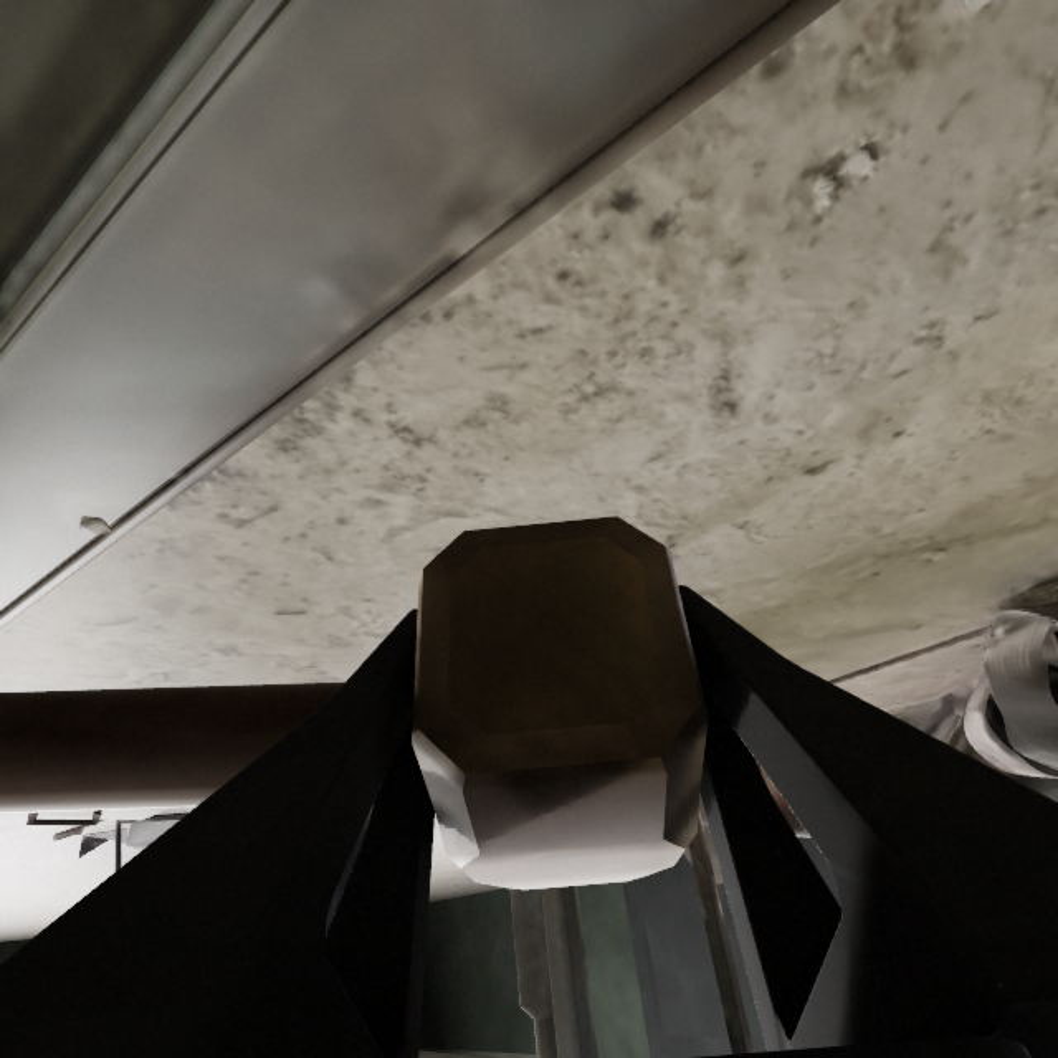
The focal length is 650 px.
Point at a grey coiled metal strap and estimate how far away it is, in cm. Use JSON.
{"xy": [1034, 736], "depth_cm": 109.5}
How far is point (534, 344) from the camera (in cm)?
39.8
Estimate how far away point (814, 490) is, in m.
0.58
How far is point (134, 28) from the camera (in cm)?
14.0
